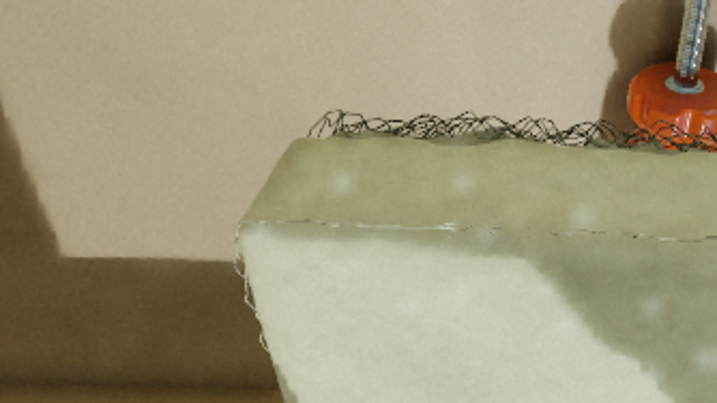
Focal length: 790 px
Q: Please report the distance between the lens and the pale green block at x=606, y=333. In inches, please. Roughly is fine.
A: Close to 3 in.
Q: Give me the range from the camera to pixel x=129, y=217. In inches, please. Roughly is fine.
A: About 11 in.
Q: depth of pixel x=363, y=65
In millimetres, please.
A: 234 mm, roughly.
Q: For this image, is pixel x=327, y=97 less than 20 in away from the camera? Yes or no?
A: yes
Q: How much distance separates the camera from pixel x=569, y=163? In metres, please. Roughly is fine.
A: It's roughly 0.09 m from the lens.
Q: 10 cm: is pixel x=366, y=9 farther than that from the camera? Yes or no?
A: yes
